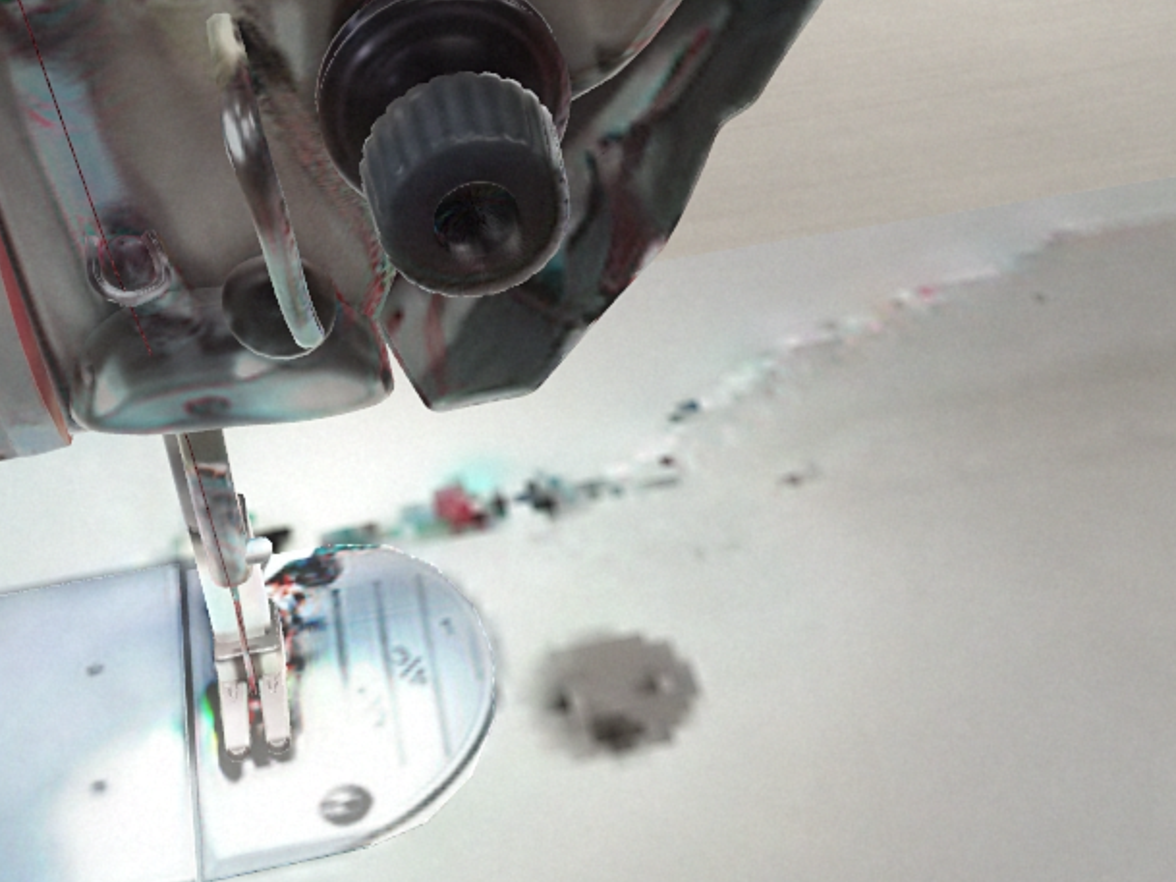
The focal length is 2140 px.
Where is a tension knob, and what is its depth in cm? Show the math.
Position in the image: (476, 182)
Edges: (443, 75), (486, 293)
Size in the image = √((486 − 443)² + (293 − 75)²) = 222 px
Real size ≈ 2.0 cm
Depth = focal length × real size ÷ size in the image = 2140 × 2.0 ÷ 222 = 19.3 cm
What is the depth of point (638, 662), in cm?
31.4
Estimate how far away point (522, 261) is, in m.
0.194
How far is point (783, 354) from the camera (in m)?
0.370
